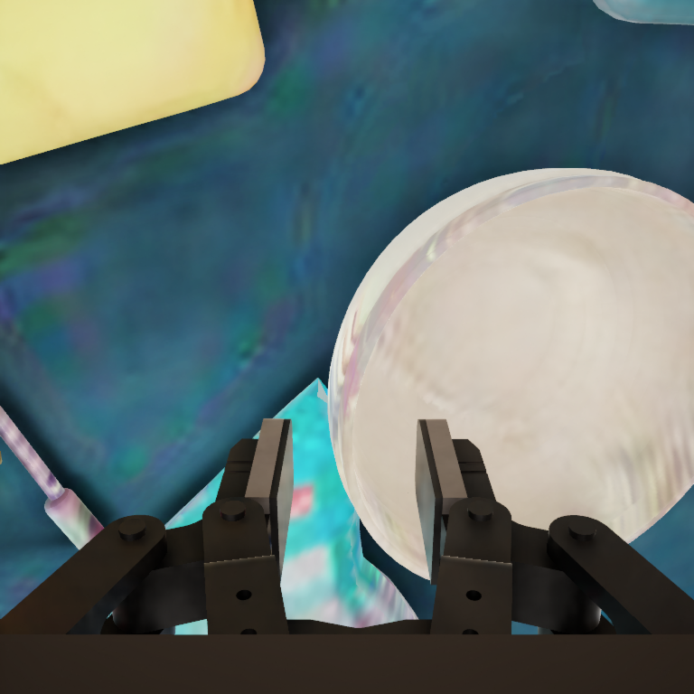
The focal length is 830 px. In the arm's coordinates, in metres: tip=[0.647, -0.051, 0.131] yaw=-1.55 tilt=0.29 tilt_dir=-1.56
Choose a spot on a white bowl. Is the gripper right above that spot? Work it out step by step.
White bowl: pixel (406, 246)
Where the gripper would land: (286, 348)
Offset right in the picture ≈ 0.021 m
Offset up in the picture ≈ 0.047 m
Picture right, in the arm's axes = (cos(yaw), sin(yaw)) = (cos(-1.55), sin(-1.55)) = (0.021, -1.000)
Picture up, in the arm's axes = (-sin(yaw), cos(yaw)) = (1.000, 0.021)
Move = offset right × picture right + offset up × picture up = 0.021 × (0.021, -1.000) + 0.047 × (1.000, 0.021) = (0.047, -0.020) m
New position = tip + move = (0.647, -0.051) + (0.047, -0.020) = (0.694, -0.071) m
Distance to move = √(0.047² + (-0.020)²) = 0.051 m
Lined up (within 0.02 m)? 0.051 ≥ 0.02, so no
